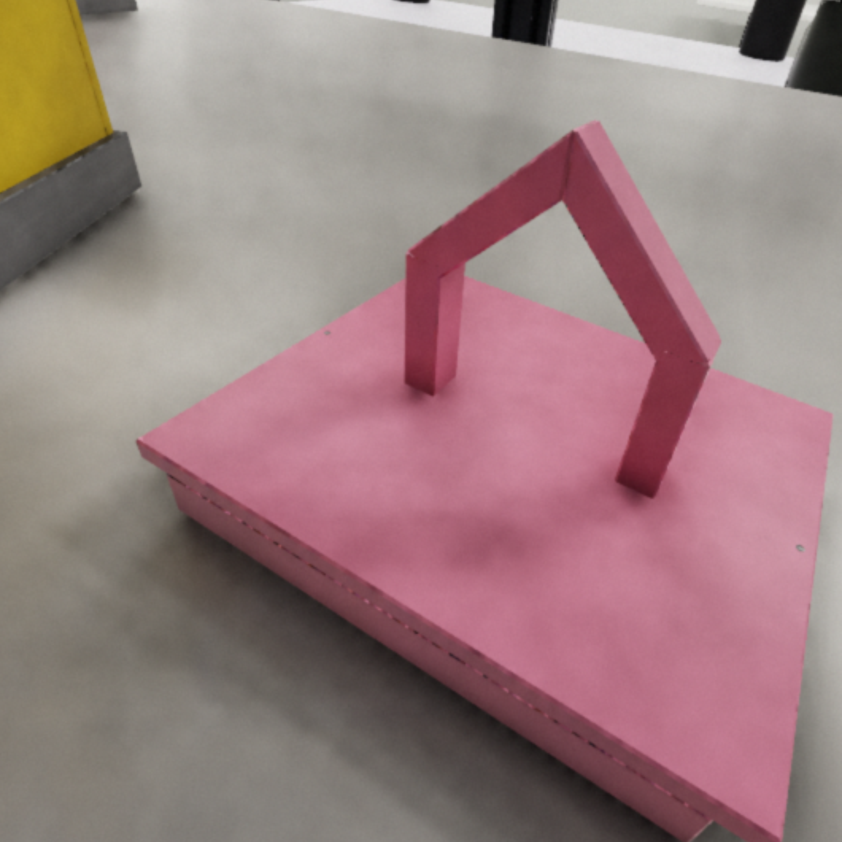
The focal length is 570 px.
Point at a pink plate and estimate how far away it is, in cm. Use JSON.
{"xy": [626, 593], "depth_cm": 5.7}
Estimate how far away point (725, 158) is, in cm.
22.9
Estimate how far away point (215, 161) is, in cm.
16.4
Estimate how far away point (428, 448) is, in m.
0.069
